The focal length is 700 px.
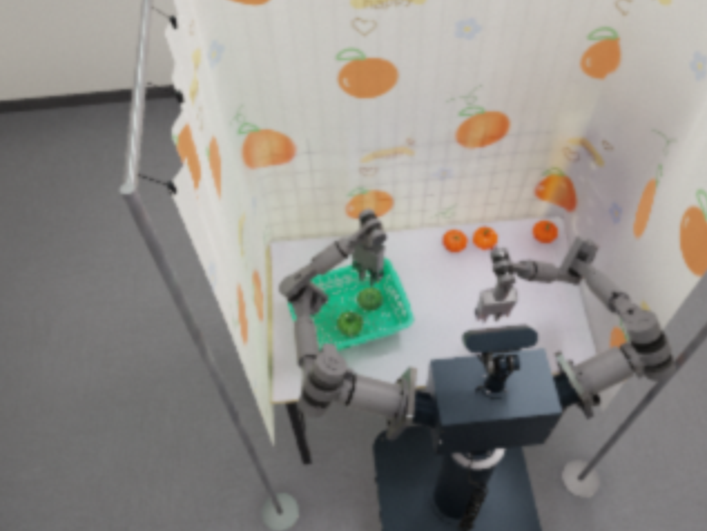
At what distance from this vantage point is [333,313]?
2.27 m

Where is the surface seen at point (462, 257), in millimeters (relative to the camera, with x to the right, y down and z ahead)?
(370, -26, 2369)

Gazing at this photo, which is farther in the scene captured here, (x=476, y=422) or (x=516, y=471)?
(x=516, y=471)

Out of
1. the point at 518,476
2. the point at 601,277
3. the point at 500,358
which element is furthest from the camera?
the point at 518,476

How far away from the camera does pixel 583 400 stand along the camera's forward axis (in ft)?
5.26

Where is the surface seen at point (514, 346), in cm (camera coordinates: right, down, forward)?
(34.0, 17.2, 148.5)

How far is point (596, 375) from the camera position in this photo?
165.0 centimetres

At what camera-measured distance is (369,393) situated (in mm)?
1629

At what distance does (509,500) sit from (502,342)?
3.758ft

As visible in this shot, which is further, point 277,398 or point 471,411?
point 277,398

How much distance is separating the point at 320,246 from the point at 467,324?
0.57 metres

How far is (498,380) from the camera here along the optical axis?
1.54m

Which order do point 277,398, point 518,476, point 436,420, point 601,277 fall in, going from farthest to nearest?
1. point 518,476
2. point 277,398
3. point 601,277
4. point 436,420

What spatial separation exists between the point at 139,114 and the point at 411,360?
129.8 cm

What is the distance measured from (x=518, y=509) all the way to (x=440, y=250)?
91.7 cm

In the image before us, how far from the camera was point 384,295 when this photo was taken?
7.518ft

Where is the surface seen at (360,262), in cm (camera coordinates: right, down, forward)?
(2.0, -1.0, 204.0)

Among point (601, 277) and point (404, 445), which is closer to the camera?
point (601, 277)

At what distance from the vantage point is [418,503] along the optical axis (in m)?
2.41

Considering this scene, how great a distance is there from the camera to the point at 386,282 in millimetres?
2264

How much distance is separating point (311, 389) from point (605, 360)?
69.6 centimetres

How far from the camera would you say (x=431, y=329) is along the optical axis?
2227mm

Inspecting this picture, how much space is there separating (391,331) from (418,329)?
15.0cm
